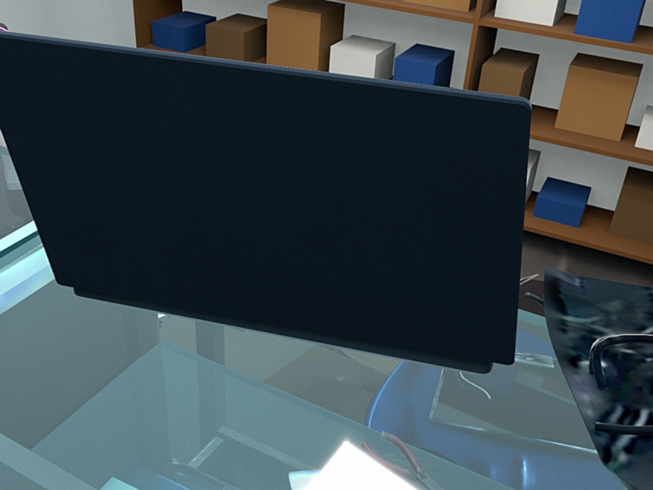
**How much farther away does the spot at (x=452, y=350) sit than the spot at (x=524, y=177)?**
137 millimeters.

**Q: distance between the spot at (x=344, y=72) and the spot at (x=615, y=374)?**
2492 millimeters.

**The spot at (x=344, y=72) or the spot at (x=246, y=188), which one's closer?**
The spot at (x=246, y=188).

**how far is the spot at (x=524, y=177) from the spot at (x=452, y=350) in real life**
190 millimeters.

